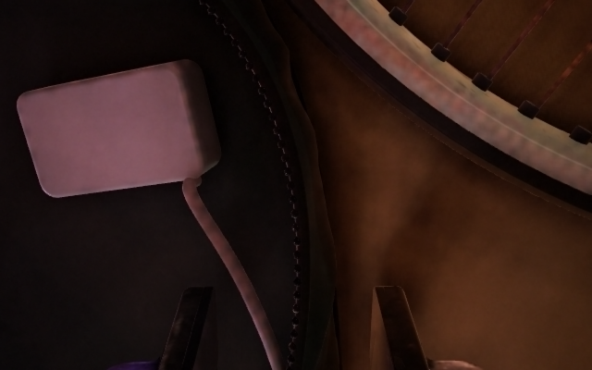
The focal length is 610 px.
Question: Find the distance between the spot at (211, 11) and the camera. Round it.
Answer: The spot at (211, 11) sits about 11 cm away.

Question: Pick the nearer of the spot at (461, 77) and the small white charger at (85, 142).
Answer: Closer: the spot at (461, 77)

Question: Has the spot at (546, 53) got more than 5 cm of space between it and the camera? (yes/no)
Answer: Yes.

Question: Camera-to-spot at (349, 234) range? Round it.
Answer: Depth: 15 cm.

